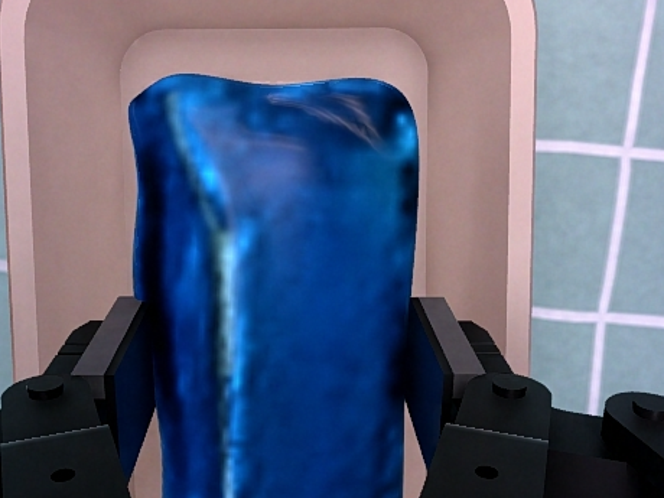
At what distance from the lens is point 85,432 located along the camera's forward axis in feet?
0.300

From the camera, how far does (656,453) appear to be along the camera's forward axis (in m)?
0.100

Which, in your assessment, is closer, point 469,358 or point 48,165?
point 469,358

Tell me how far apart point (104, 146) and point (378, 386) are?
0.099 meters

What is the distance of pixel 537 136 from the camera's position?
0.732 ft

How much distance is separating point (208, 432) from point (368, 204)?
0.053 meters

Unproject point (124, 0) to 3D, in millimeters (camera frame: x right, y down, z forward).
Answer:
(-50, -60, 190)

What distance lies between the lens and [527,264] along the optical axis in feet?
0.569

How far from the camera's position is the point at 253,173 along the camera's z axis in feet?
0.463

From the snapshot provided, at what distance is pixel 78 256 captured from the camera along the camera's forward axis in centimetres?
18.9

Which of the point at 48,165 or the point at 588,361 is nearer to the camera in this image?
the point at 48,165

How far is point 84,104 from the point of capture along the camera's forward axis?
0.191 m

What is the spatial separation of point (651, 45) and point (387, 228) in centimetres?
12.0

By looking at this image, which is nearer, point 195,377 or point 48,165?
point 195,377

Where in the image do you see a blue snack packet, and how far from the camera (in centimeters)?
(280, 214), 14.2 centimeters

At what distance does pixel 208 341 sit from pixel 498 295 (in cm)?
6.9

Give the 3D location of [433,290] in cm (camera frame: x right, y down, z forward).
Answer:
(2.8, 1.1, 21.6)

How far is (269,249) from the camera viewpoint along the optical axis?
0.469ft
